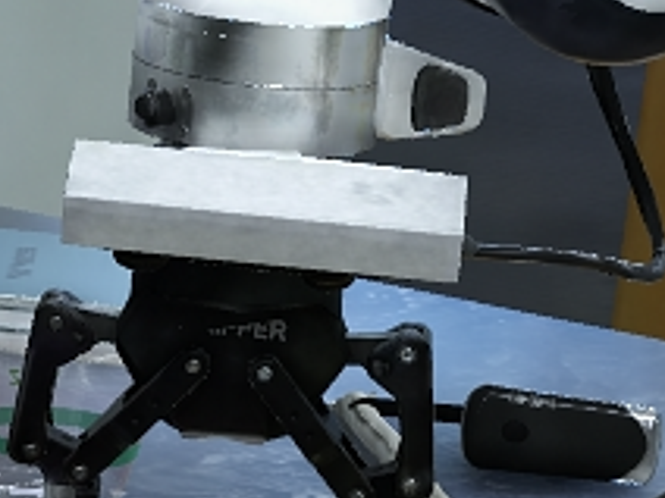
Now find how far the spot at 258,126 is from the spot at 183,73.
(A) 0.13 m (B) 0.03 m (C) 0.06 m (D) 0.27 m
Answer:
(B)
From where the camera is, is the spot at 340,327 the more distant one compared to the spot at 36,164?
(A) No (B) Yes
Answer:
(A)
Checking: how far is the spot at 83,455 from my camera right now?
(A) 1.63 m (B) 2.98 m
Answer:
(A)
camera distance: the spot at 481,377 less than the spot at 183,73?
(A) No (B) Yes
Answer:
(A)
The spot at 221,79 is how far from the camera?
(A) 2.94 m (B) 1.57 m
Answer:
(B)
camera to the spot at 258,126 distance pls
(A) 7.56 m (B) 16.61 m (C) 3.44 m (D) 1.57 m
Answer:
(D)
